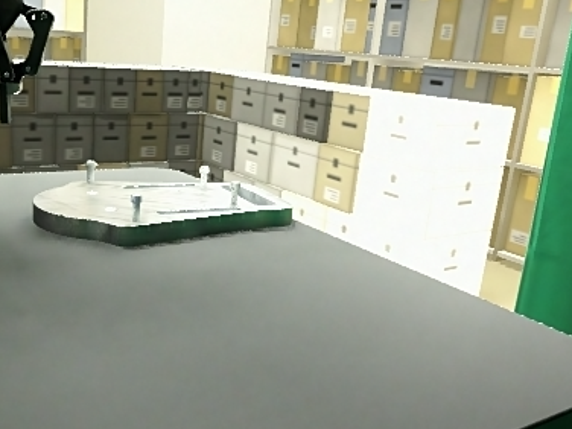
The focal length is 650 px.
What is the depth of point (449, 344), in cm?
45.6
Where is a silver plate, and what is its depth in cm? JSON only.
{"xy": [162, 213], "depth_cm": 66.7}
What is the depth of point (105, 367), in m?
0.392
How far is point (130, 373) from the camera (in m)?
0.387
